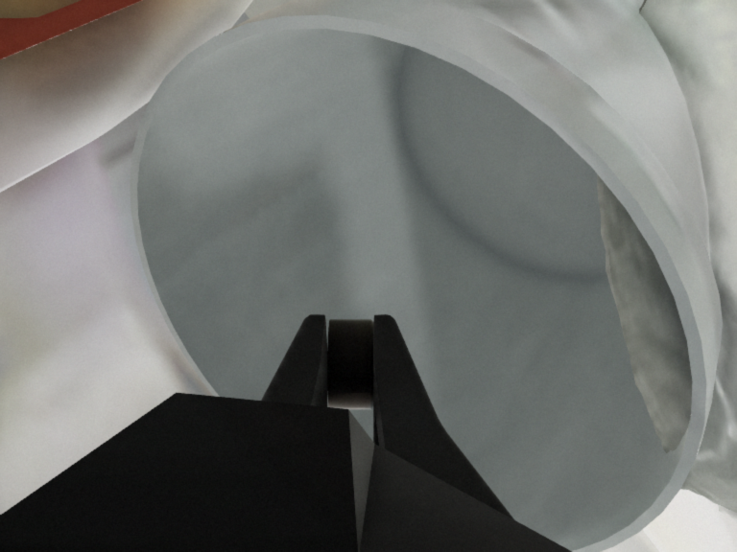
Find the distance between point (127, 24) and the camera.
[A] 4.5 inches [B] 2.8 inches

[A] 4.5 inches

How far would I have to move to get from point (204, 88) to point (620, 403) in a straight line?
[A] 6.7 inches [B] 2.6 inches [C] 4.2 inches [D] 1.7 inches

[C] 4.2 inches

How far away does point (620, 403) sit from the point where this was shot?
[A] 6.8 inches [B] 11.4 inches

[A] 6.8 inches

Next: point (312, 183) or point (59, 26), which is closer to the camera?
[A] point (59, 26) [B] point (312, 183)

[A] point (59, 26)

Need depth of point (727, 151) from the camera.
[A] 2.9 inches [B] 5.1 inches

[B] 5.1 inches

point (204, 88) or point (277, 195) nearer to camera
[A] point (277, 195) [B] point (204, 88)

[B] point (204, 88)

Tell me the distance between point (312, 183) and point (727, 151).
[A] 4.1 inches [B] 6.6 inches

[A] 4.1 inches

